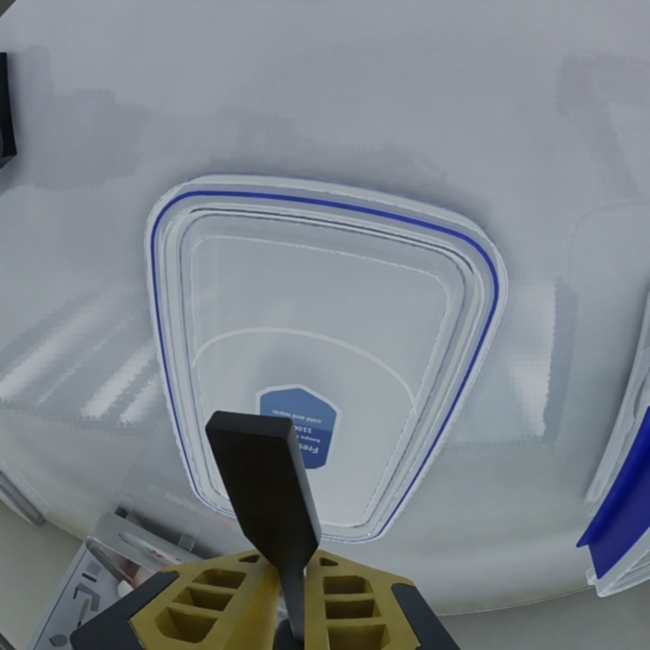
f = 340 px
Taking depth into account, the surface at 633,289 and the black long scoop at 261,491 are 15 cm apart.
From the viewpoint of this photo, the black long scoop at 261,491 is 6 cm away.
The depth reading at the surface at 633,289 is 9 cm.
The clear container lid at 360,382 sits 12 cm from the camera.
